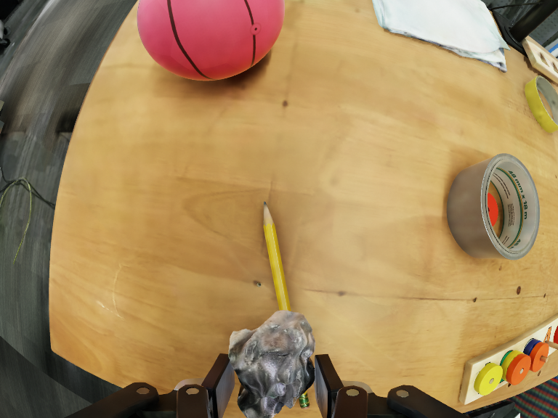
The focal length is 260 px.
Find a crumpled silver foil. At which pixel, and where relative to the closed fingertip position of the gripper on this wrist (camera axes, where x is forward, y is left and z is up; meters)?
[283,377], offset (-0.022, -0.005, 0.011)

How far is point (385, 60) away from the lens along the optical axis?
0.22 meters

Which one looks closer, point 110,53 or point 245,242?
point 245,242

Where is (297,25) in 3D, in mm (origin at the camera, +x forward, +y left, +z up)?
(226, -20, 196)

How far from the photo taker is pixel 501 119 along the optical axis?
8.45 inches

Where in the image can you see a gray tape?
(520, 191)

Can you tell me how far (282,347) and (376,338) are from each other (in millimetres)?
127

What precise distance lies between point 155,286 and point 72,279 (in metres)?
0.10

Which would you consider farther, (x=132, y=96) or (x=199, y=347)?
(x=132, y=96)

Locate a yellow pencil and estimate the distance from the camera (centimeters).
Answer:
(276, 274), 18.9 centimeters

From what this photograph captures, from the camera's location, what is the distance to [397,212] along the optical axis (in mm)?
202

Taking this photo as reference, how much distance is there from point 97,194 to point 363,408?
0.26 m

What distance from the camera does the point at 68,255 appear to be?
19.8 centimetres

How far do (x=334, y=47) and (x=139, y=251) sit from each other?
10.55 inches

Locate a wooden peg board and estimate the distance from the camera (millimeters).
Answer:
[466, 394], 166 millimeters

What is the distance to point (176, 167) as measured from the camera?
0.21m

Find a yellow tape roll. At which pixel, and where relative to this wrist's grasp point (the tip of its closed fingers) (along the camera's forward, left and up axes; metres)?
(545, 118), offset (0.078, -0.363, 0.209)

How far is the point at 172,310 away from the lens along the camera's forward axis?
0.19 metres

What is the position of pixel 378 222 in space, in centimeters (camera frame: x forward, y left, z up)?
(20.1, -8.1, -1.1)

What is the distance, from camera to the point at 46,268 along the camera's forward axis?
1.02 m

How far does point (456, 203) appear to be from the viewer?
0.614 ft
